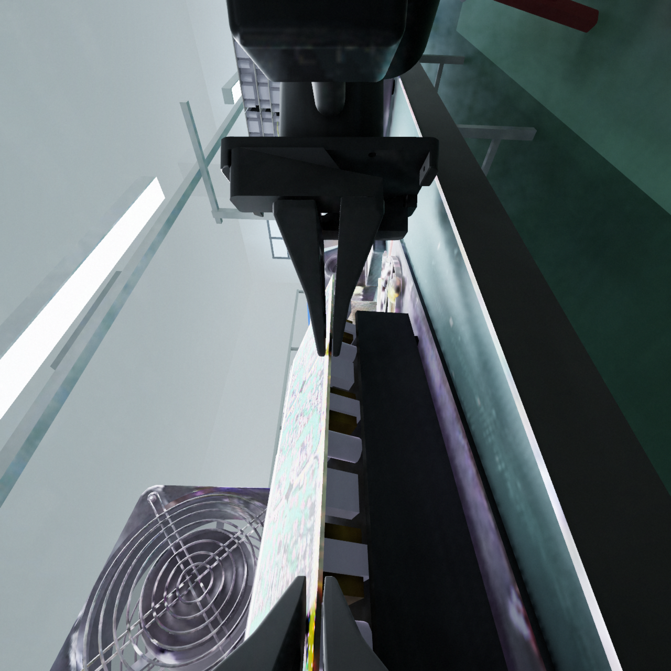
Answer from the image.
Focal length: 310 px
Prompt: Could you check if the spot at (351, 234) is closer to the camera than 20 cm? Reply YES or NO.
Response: YES

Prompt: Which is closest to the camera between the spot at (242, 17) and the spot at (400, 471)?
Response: the spot at (242, 17)

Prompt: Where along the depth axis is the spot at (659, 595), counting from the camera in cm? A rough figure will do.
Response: 7 cm

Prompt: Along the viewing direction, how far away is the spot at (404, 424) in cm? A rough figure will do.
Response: 15 cm

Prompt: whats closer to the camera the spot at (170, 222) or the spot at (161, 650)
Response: the spot at (161, 650)

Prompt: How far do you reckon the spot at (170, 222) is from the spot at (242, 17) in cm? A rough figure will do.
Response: 143 cm

